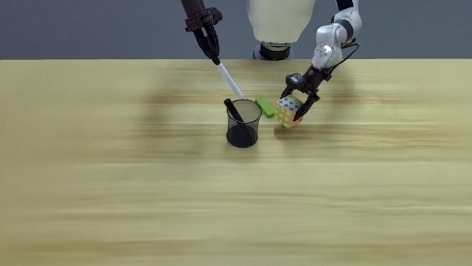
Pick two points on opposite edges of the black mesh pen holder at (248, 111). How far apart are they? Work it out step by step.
Real span: about 12.4 cm
Edge pixels: (242, 147), (244, 98)
Apparent span = sqrt((244 - 242)^2 + (147 - 98)^2) = 49 px
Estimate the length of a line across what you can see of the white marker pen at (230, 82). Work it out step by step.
Real span: about 10.4 cm
Edge pixels: (217, 62), (240, 97)
Apparent span = sqrt((240 - 217)^2 + (97 - 62)^2) = 42 px
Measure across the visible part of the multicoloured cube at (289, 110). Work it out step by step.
Real span: about 7.3 cm
Edge pixels: (282, 98), (296, 123)
Apparent span = sqrt((296 - 282)^2 + (123 - 98)^2) = 29 px
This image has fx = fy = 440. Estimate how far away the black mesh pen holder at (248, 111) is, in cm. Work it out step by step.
Depth = focal length * real span / apparent span = 440 * 12.4 / 49 = 111.3 cm
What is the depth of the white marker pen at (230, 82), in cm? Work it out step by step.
Depth = focal length * real span / apparent span = 440 * 10.4 / 42 = 109.0 cm
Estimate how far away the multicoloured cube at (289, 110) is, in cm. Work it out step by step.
Depth = focal length * real span / apparent span = 440 * 7.3 / 29 = 110.8 cm
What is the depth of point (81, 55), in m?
2.64
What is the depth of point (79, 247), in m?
0.90
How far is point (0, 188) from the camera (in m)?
0.98
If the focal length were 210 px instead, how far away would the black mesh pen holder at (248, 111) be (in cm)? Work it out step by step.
Depth = focal length * real span / apparent span = 210 * 12.4 / 49 = 53.1 cm
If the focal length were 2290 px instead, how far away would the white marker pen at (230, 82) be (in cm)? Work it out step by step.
Depth = focal length * real span / apparent span = 2290 * 10.4 / 42 = 567.0 cm
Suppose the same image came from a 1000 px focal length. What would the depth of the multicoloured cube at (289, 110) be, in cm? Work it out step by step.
Depth = focal length * real span / apparent span = 1000 * 7.3 / 29 = 251.7 cm
